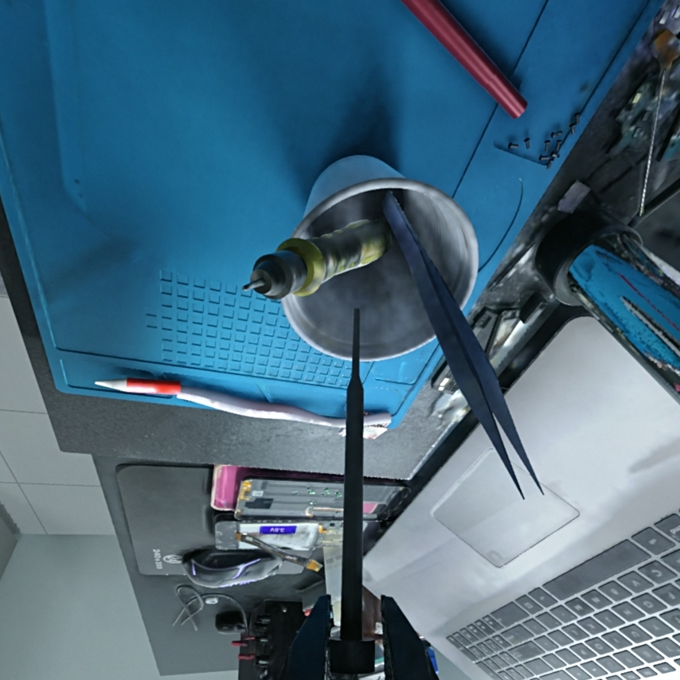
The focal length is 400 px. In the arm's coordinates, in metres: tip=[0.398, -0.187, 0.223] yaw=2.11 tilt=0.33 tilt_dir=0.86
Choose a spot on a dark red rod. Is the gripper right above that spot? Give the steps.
Dark red rod: at (463, 51)
Spot straight below the gripper: (315, 283)
Offset right in the picture ≈ 0.057 m
Offset up in the picture ≈ 0.095 m
Picture right, in the arm's axes = (cos(yaw), sin(yaw)) = (cos(2.11), sin(2.11)) = (-0.513, 0.858)
Picture up, in the arm's axes = (-sin(yaw), cos(yaw)) = (-0.858, -0.513)
Move = offset right × picture right + offset up × picture up = 0.057 × (-0.513, 0.858) + 0.095 × (-0.858, -0.513) = (-0.111, 0.000) m
Target = tip + move = (0.398, -0.187) + (-0.111, 0.000) = (0.287, -0.187) m
Distance to move = √((-0.111)² + 0.000²) = 0.111 m
Lined up (within 0.02 m)? 0.111 ≥ 0.02, so no
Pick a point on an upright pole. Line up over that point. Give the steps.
Upright pole: at (671, 305)
Spot straight below the gripper: (315, 283)
Offset right in the picture ≈ 0.132 m
Offset up in the picture ≈ 0.028 m (measured parallel to the ground, though from here the point appears below the landing spot)
Picture right, in the arm's axes = (cos(yaw), sin(yaw)) = (cos(2.11), sin(2.11)) = (-0.513, 0.858)
Picture up, in the arm's axes = (-sin(yaw), cos(yaw)) = (-0.858, -0.513)
Move = offset right × picture right + offset up × picture up = 0.132 × (-0.513, 0.858) + 0.028 × (-0.858, -0.513) = (-0.092, 0.099) m
Target = tip + move = (0.398, -0.187) + (-0.092, 0.099) = (0.306, -0.088) m
Distance to move = √((-0.092)² + 0.099²) = 0.135 m
Lined up to begin with (within 0.02 m)? 0.135 ≥ 0.02, so no
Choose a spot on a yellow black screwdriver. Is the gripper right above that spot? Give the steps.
Yellow black screwdriver: at (293, 273)
Spot straight below the gripper: (315, 283)
Offset right in the picture ≈ -0.008 m
Offset up in the picture ≈ 0.067 m
Picture right, in the arm's axes = (cos(yaw), sin(yaw)) = (cos(2.11), sin(2.11)) = (-0.513, 0.858)
Picture up, in the arm's axes = (-sin(yaw), cos(yaw)) = (-0.858, -0.513)
Move = offset right × picture right + offset up × picture up = -0.008 × (-0.513, 0.858) + 0.067 × (-0.858, -0.513) = (-0.053, -0.041) m
Target = tip + move = (0.398, -0.187) + (-0.053, -0.041) = (0.345, -0.228) m
Distance to move = √((-0.053)² + (-0.041)²) = 0.067 m
Lined up (within 0.02 m)? 0.067 ≥ 0.02, so no
